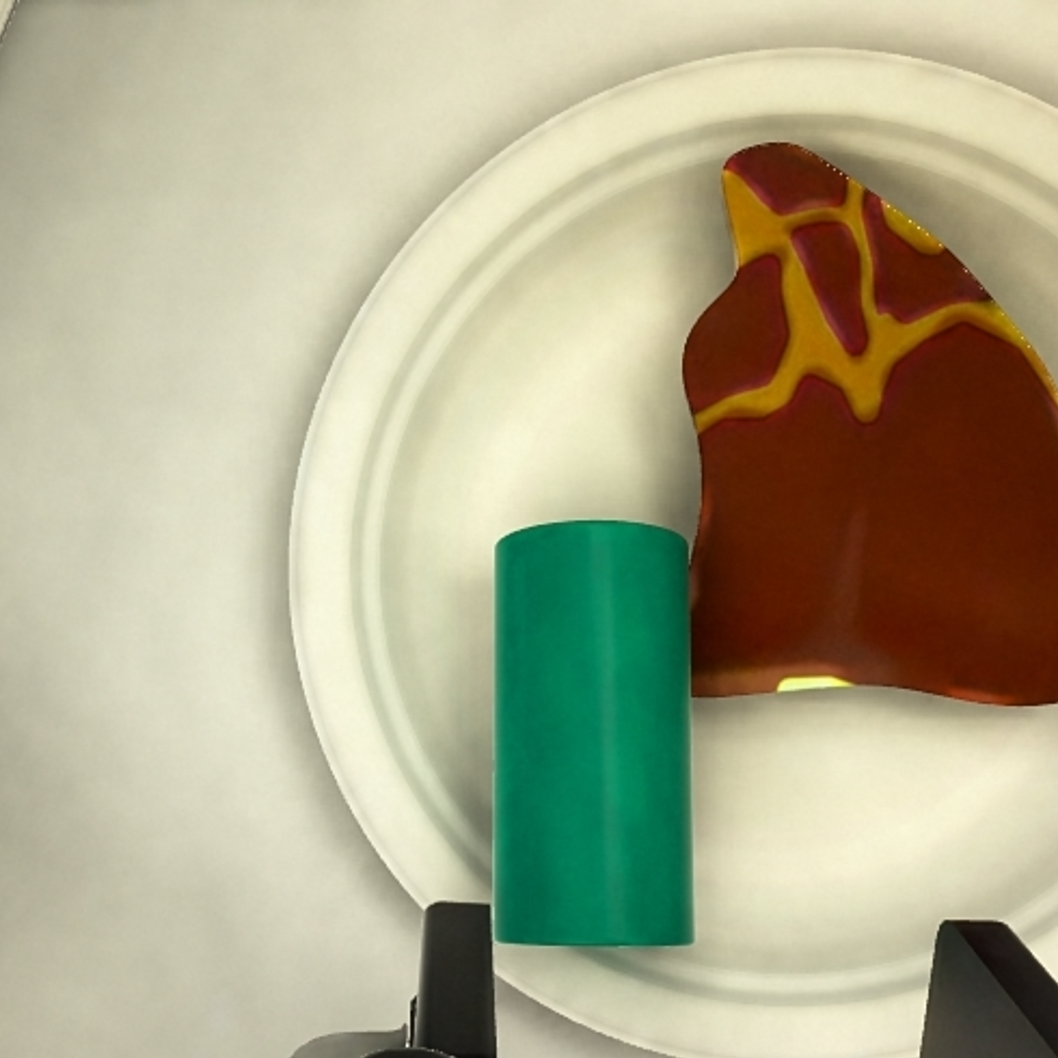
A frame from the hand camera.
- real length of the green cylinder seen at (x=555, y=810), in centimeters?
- 5.9 cm
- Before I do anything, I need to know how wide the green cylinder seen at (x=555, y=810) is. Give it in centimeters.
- 2.8 cm
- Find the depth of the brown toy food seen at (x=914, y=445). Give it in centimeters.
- 21.3 cm
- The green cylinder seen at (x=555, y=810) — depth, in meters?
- 0.201 m
